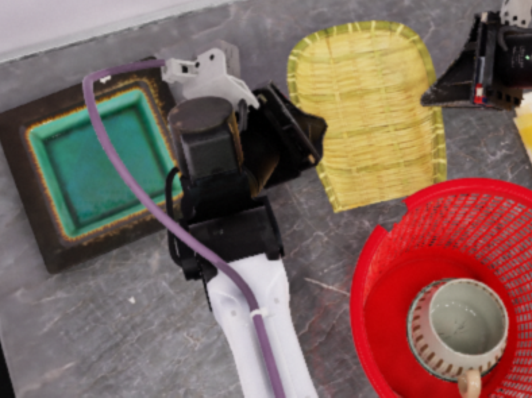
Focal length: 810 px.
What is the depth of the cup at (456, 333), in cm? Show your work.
Physical span: about 10.6 cm
Edge pixels: (436, 370), (484, 284)
Apparent span = sqrt((484 - 436)^2 + (370 - 284)^2) = 98 px
Depth = focal length * physical span / apparent span = 810 * 10.6 / 98 = 87.6 cm
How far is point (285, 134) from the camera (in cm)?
79.6
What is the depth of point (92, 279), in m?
0.942
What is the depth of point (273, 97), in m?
0.794
